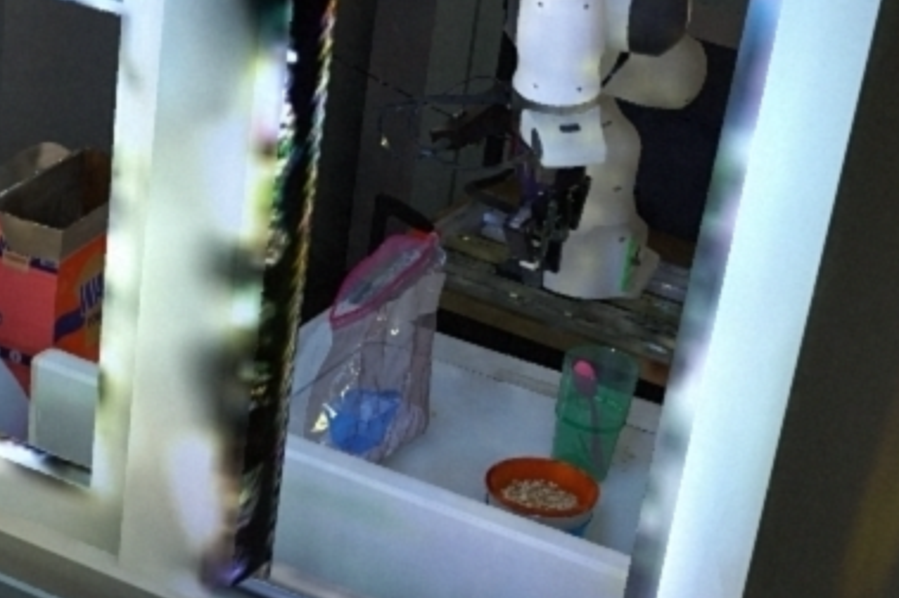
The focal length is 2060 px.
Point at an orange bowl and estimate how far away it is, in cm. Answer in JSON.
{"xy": [570, 482], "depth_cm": 217.0}
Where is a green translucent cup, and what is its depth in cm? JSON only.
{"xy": [596, 425], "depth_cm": 223.1}
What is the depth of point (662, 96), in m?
2.708
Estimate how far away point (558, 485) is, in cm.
217.5
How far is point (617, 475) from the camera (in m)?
2.312
